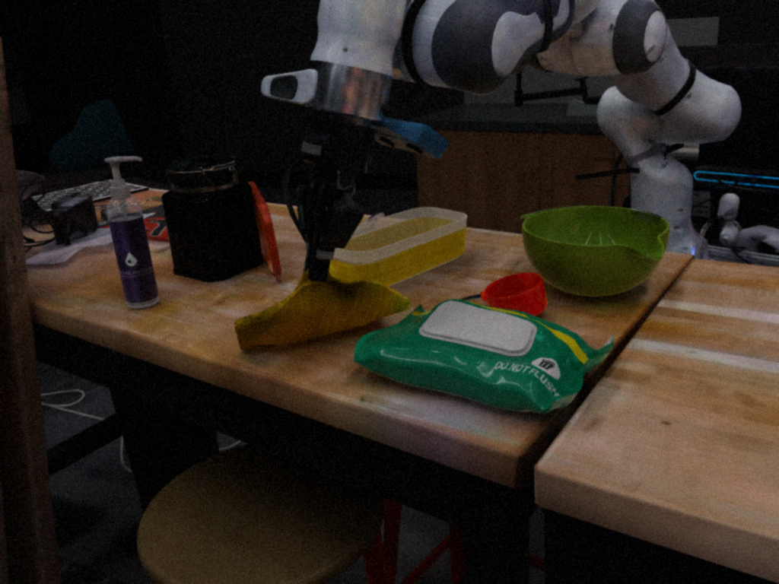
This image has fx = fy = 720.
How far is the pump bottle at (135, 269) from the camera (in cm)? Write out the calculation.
Physical span ≈ 15.5 cm
Edge pixels: (121, 200), (143, 307)
Span in pixels = √((143 − 121)² + (307 − 200)²) = 109 px
Distance = focal length × physical span / span in pixels = 720 × 15.5 / 109 = 102.4 cm
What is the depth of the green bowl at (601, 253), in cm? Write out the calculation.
Physical span ≈ 17.2 cm
Edge pixels: (524, 250), (664, 250)
Span in pixels = 664 − 524 = 140 px
Distance = focal length × physical span / span in pixels = 720 × 17.2 / 140 = 88.5 cm
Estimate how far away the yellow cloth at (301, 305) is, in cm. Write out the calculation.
Physical span ≈ 17.6 cm
Edge pixels: (235, 322), (384, 285)
Span in pixels = √((384 − 235)² + (322 − 285)²) = 154 px
Distance = focal length × physical span / span in pixels = 720 × 17.6 / 154 = 82.3 cm
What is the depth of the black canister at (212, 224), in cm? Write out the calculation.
Physical span ≈ 19.4 cm
Edge pixels: (201, 155), (221, 281)
Span in pixels = √((221 − 201)² + (281 − 155)²) = 128 px
Distance = focal length × physical span / span in pixels = 720 × 19.4 / 128 = 109.1 cm
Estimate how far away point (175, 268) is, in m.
1.144
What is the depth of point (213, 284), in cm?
109.6
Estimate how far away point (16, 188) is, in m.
1.027
